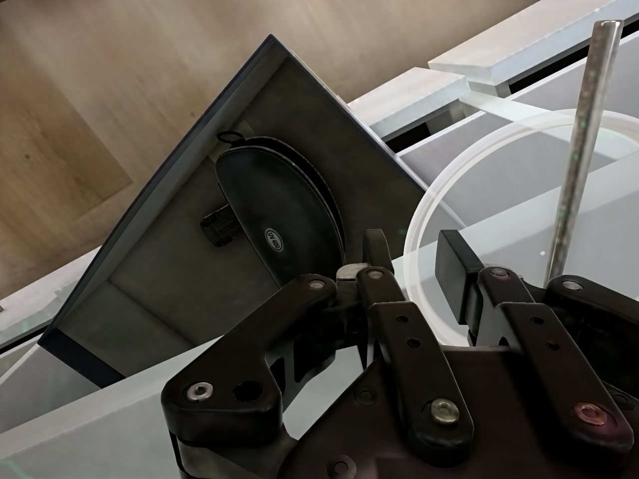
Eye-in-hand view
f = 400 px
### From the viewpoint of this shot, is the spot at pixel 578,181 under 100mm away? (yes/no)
no

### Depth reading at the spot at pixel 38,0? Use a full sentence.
The camera sees the spot at pixel 38,0 at a depth of 684mm.

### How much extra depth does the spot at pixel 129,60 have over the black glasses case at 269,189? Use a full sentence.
The depth offset of the spot at pixel 129,60 relative to the black glasses case at 269,189 is 412mm.

